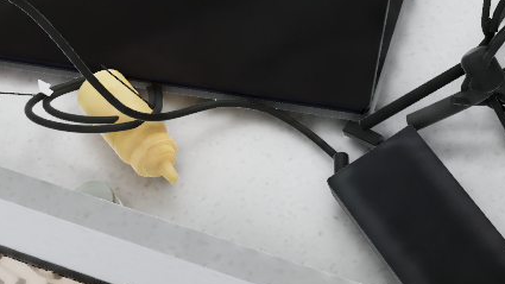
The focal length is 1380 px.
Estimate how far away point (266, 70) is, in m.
1.013
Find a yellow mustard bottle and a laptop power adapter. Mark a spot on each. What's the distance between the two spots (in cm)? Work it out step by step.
Yellow mustard bottle: at (156, 150), depth ≈ 98.3 cm
Laptop power adapter: at (408, 221), depth ≈ 92.7 cm
Difference in the image plane ≈ 18.5 cm
Depth difference = 98.3 - 92.7 = 5.6 cm
Total distance = √(difference in the image plane² + depth difference²) = √(18.5² + 5.6²) = 19.3 cm
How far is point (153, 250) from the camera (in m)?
0.862
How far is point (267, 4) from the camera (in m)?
1.024
